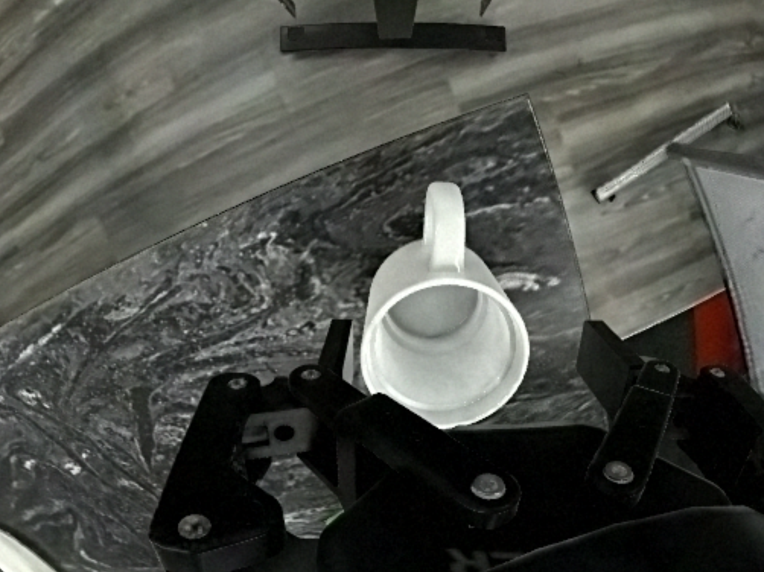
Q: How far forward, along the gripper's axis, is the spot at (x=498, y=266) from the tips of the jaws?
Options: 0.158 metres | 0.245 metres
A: 0.158 metres
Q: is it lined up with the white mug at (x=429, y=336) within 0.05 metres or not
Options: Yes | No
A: No
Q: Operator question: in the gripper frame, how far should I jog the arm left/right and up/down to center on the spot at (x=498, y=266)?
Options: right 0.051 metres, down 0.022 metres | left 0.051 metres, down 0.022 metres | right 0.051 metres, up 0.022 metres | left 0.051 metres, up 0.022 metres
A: right 0.051 metres, down 0.022 metres
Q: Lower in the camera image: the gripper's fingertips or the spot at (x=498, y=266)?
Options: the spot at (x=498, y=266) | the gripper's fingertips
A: the gripper's fingertips
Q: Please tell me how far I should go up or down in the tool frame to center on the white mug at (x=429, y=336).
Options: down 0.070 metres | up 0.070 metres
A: down 0.070 metres
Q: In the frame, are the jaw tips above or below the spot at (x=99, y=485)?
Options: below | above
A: above
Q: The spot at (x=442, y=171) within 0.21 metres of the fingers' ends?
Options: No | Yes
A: Yes
